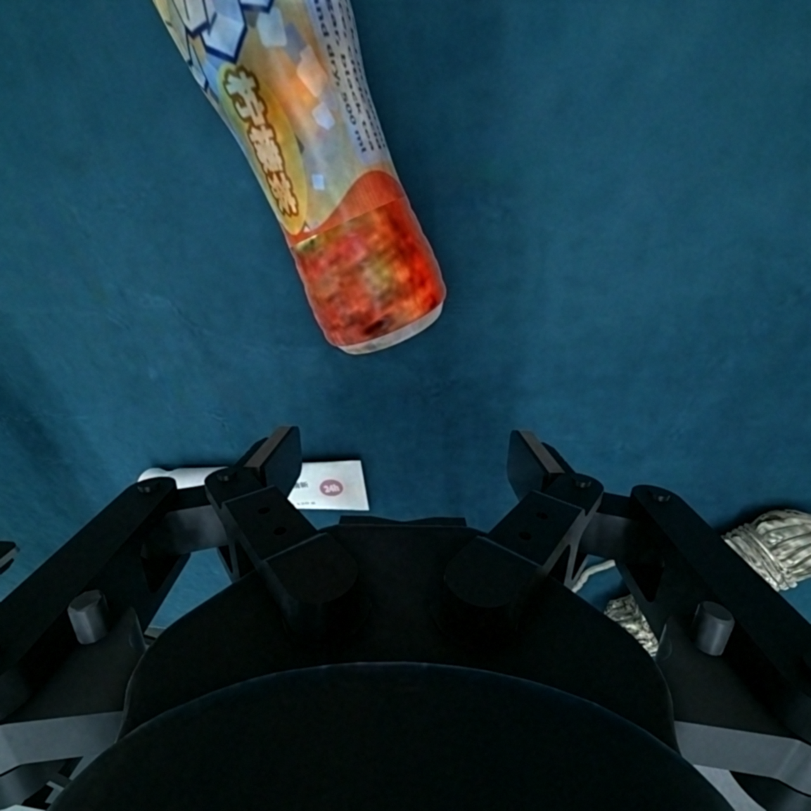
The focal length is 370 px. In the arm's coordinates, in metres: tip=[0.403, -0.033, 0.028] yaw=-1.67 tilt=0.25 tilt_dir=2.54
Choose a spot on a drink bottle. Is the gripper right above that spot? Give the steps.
Drink bottle: pixel (239, 51)
Going straight down, the gripper lands at: (423, 356)
Offset right in the image ≈ -0.059 m
Offset up in the image ≈ 0.131 m
Image right, in the arm's axes = (cos(yaw), sin(yaw)) = (cos(-1.67), sin(-1.67)) = (-0.099, -0.995)
Image up, in the arm's axes = (-sin(yaw), cos(yaw)) = (0.995, -0.099)
Move = offset right · image right + offset up · image up = -0.059 · (-0.099, -0.995) + 0.131 · (0.995, -0.099) = (0.136, 0.046) m
Target = tip + move = (0.403, -0.033) + (0.136, 0.046) = (0.539, 0.013) m
Distance to move = √(0.136² + 0.046²) = 0.144 m
Lined up (within 0.02 m)? 0.144 ≥ 0.02, so no
